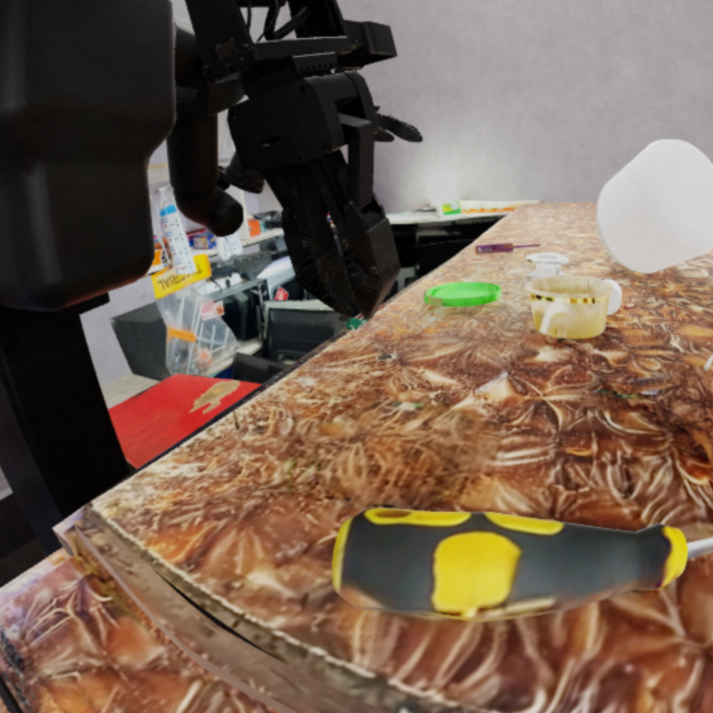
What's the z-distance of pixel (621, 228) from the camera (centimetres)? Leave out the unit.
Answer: 39.6
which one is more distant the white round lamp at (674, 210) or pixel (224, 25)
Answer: white round lamp at (674, 210)
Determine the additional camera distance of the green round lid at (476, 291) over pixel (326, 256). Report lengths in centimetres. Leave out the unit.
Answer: 13.1
